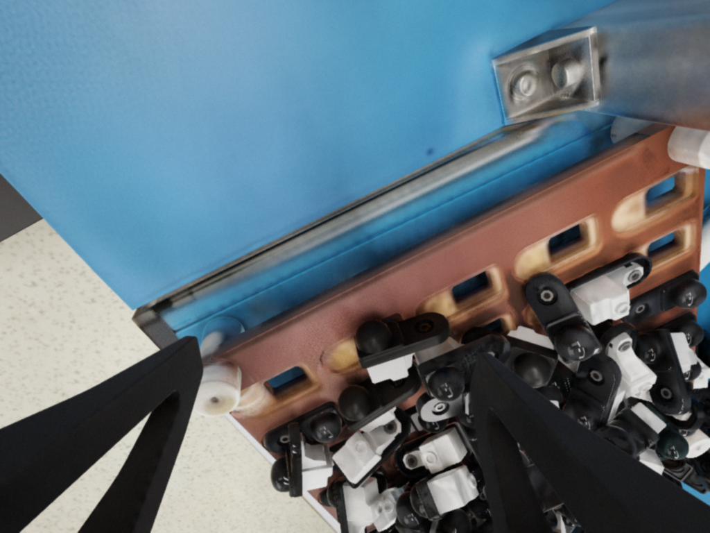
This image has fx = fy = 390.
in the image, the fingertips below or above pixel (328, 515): above
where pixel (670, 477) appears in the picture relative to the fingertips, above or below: below
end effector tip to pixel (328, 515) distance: 34.2 cm
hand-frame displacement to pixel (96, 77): left by 11.6 cm, up by 6.4 cm and forward by 11.1 cm
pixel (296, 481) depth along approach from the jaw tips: 5.3 cm
